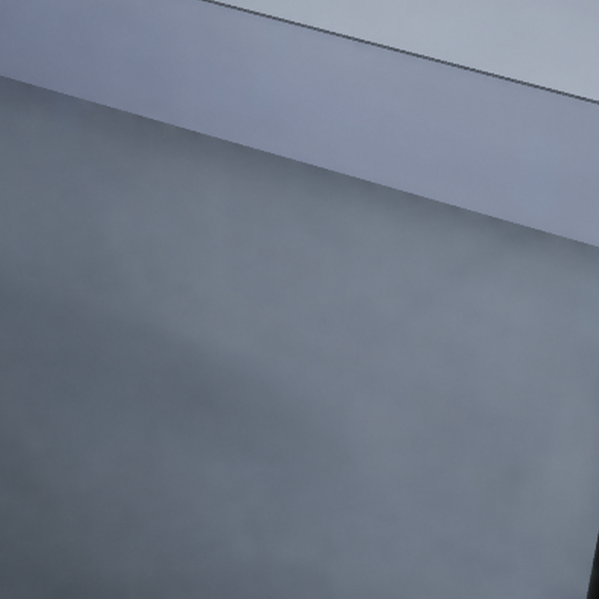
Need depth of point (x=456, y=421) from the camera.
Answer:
492 millimetres.
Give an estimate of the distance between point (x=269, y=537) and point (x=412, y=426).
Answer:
80 millimetres.
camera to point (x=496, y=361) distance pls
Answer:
471 millimetres.
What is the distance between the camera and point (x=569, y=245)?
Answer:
435 millimetres.
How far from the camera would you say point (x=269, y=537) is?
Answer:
560 millimetres.
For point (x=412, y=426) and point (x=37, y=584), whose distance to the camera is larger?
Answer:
Point (x=37, y=584).
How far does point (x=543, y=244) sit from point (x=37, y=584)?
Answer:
263 millimetres.
